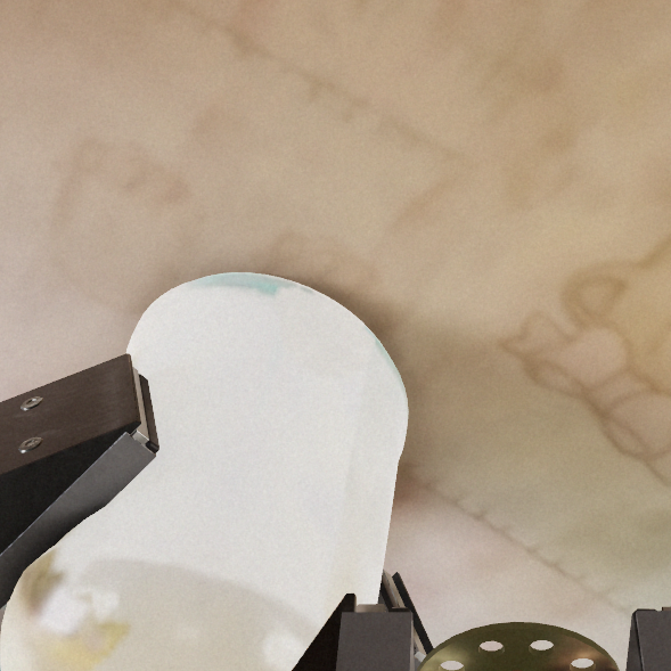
Q1. how far away is the surface at (270, 487) from the camera in this shot
Answer in cm.
A1. 19.9cm or so.

Q2. Between the surface at (374, 438) and the surface at (468, 660), what's closest to the camera?
A2. The surface at (468, 660) is in front.

Q3. depth of the surface at (346, 632)
Answer in cm.
A3. Depth: 10.8cm.

Q4. Let me know the depth of the surface at (381, 644). Answer in cm.
A4. Approximately 10.7cm.

Q5. How far is the surface at (163, 383) to the surface at (346, 632)? Answer in cm.
A5. Somewhere around 11.1cm.

Q6. Looking at this photo, what's the depth of the surface at (163, 383)? Answer in cm.
A6. It's roughly 21.4cm from the lens.

Q7. Please tell me the depth of the surface at (310, 602) as seen from the camera. Answer in cm.
A7. 19.0cm or so.

Q8. What's the 3D distance the surface at (270, 487) to the surface at (374, 438)? Answer in cm.
A8. The distance is about 3.2cm.

